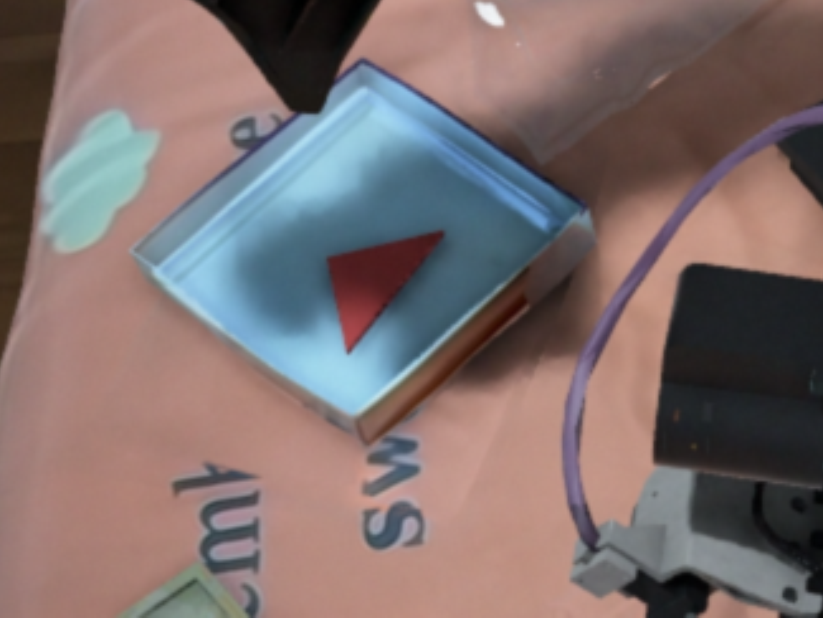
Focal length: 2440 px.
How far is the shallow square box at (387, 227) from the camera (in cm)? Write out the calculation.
Physical span ≈ 17.4 cm
Edge pixels: (240, 357), (488, 139)
Span in the image = √((488 − 240)² + (357 − 139)²) = 330 px
Depth = focal length × physical span ÷ span in the image = 2440 × 17.4 ÷ 330 = 128.7 cm
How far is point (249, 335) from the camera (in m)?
1.21
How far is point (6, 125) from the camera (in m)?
1.94
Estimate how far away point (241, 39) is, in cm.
88.5
